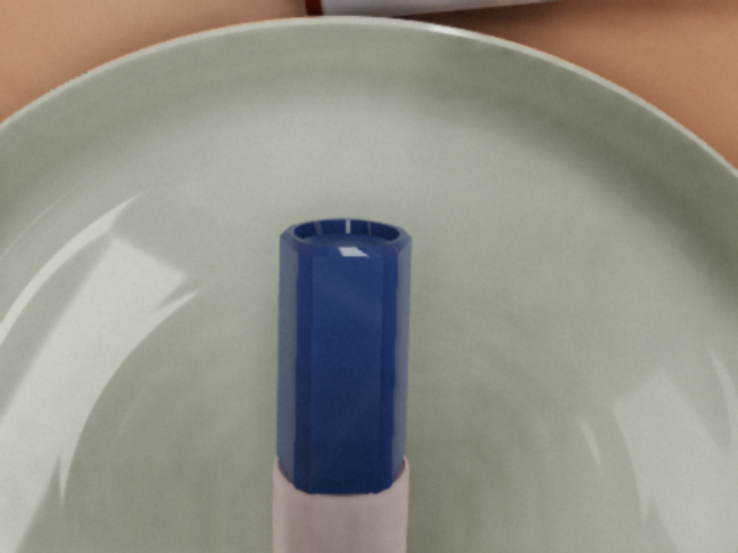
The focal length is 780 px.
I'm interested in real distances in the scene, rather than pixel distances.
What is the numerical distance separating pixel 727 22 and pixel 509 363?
0.067 meters

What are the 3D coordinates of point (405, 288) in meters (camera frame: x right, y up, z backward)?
(0.004, -0.001, -0.096)

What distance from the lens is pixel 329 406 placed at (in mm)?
93

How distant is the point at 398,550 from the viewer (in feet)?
0.336

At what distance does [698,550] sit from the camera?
149 mm

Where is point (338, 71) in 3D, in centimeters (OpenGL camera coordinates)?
(-0.5, 3.1, -11.8)

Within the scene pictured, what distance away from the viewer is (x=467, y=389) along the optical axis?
0.140m

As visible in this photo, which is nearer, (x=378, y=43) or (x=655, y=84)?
(x=378, y=43)

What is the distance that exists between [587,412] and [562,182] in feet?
0.138

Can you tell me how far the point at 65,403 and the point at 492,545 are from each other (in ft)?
0.272

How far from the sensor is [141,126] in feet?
0.403

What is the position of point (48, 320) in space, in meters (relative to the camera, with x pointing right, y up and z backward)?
(-0.055, -0.008, -0.135)

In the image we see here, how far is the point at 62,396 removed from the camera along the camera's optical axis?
0.139 metres

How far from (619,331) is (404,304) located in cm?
5.7

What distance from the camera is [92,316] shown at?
0.443ft

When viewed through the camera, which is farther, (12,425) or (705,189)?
(12,425)

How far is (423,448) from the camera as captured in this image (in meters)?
0.143

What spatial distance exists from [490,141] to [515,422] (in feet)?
0.166

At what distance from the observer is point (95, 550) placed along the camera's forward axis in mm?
148

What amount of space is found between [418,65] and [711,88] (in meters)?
0.053

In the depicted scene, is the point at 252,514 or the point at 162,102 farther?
the point at 252,514
